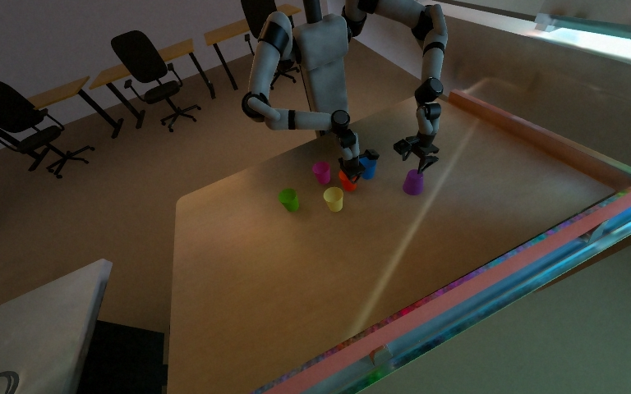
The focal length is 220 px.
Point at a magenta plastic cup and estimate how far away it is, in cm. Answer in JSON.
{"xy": [323, 168], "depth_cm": 103.3}
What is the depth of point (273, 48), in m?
0.703
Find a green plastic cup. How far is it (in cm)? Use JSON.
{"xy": [289, 194], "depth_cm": 97.0}
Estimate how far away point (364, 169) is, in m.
0.803
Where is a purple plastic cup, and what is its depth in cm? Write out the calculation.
Position in the image: (409, 187)
Edges: (412, 169), (412, 195)
Span in pixels = 195 - 169 = 26 px
Physical span ≈ 10.4 cm
Depth = focal length * physical span / span in pixels = 220 * 10.4 / 26 = 88.0 cm
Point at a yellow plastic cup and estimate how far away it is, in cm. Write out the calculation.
Position in the image: (336, 203)
Edges: (333, 187), (333, 211)
Span in pixels = 211 - 187 = 24 px
Physical span ≈ 10.0 cm
Depth = focal length * physical span / span in pixels = 220 * 10.0 / 24 = 91.7 cm
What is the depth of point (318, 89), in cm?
95.0
